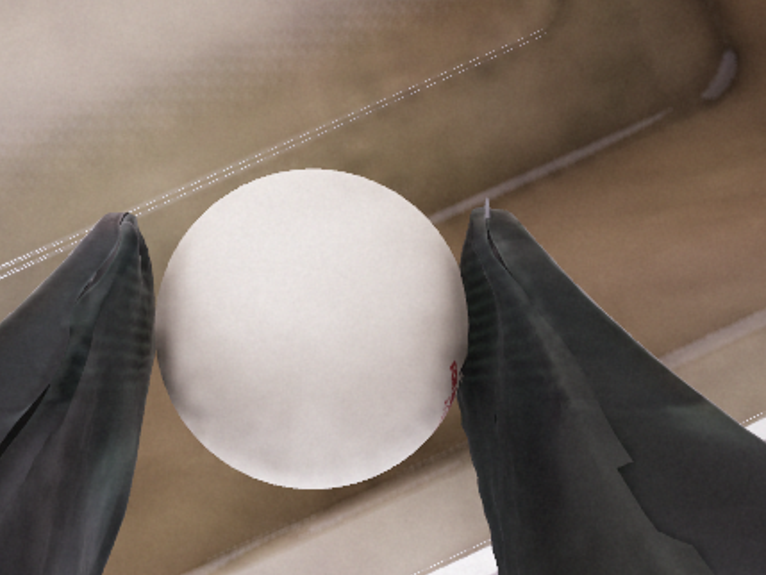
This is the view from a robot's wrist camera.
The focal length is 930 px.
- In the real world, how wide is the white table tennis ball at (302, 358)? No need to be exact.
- ~4 cm
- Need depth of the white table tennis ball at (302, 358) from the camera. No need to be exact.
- ~10 cm
